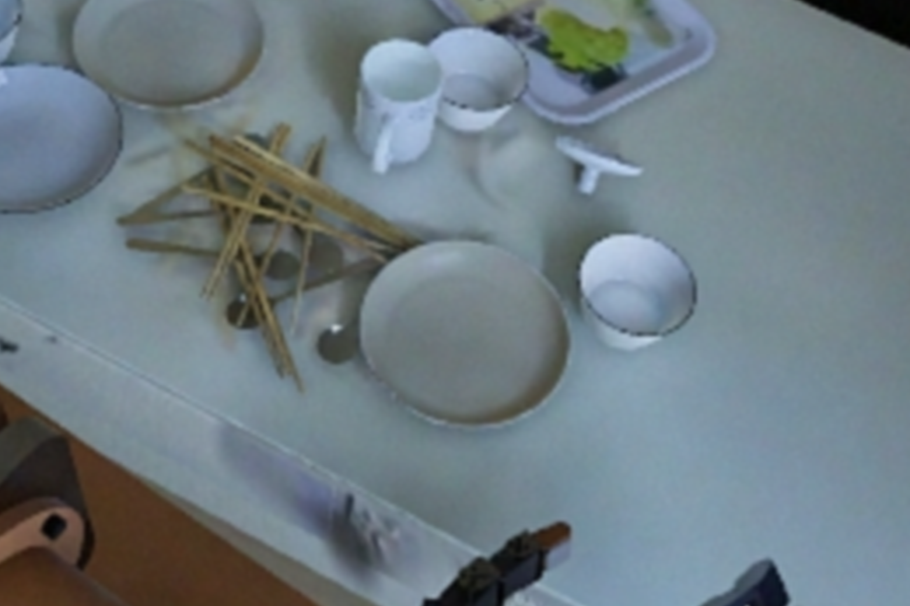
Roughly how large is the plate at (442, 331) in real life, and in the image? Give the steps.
True size ≈ 19.3 cm
Edges: (361, 332), (570, 332)
Size in pixels = 570 - 361 = 209 px
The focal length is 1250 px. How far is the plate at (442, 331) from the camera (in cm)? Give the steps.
Distance = focal length * true size / size in pixels = 1250 * 19.3 / 209 = 115.4 cm
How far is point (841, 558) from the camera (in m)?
1.084
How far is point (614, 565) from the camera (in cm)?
105.5
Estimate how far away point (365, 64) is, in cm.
120.9
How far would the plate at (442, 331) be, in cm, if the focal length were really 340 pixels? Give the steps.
Distance = focal length * true size / size in pixels = 340 * 19.3 / 209 = 31.4 cm
